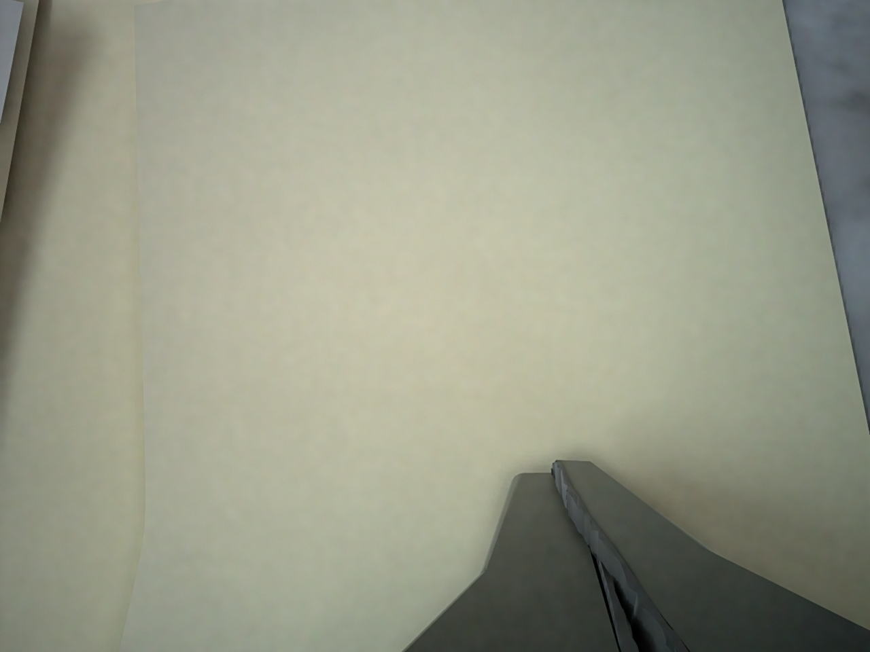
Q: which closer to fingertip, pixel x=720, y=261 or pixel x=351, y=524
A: pixel x=351, y=524
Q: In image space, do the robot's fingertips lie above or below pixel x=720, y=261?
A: below
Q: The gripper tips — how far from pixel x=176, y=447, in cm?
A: 4.3
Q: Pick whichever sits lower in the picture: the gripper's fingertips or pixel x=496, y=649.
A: pixel x=496, y=649
